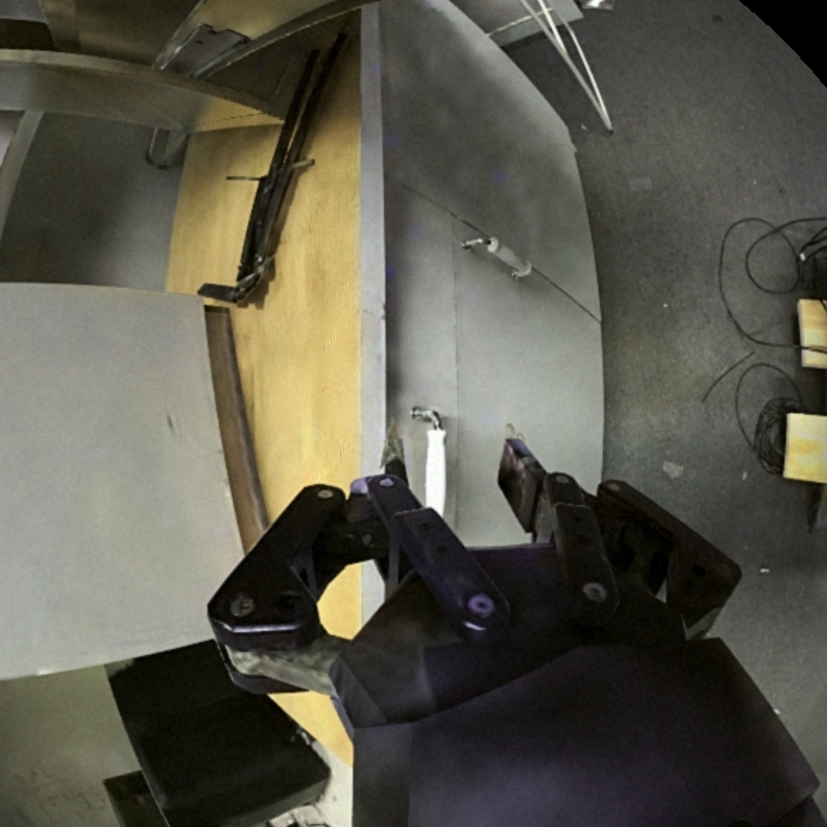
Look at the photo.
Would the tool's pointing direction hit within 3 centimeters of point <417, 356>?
yes
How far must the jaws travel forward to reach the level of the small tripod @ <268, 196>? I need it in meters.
0.297 meters
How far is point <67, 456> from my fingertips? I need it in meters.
0.322 meters
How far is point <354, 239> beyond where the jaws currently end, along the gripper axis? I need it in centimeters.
19.5 centimeters
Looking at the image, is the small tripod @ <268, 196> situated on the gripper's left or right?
left
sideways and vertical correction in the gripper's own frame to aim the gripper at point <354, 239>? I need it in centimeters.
4.5 centimeters left and 10.1 centimeters up
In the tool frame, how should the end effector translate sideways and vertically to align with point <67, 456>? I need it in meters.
0.298 meters left and 0.054 meters down
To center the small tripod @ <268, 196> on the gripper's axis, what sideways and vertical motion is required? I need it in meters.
0.140 meters left and 0.162 meters up
